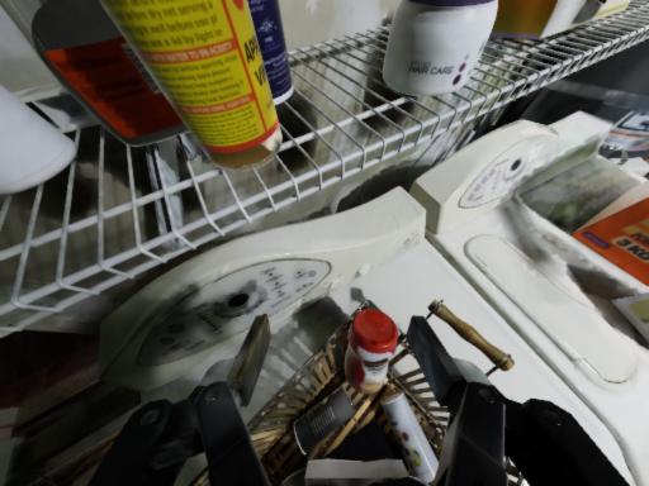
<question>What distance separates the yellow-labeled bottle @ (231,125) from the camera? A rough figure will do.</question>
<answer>13 cm</answer>
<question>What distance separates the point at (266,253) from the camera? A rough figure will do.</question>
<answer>31 cm</answer>
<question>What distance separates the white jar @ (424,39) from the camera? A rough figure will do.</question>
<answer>18 cm</answer>
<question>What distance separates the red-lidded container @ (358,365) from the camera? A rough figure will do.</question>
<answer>27 cm</answer>
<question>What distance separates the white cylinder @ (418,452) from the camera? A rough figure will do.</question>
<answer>26 cm</answer>
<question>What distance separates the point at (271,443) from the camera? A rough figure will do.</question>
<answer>29 cm</answer>
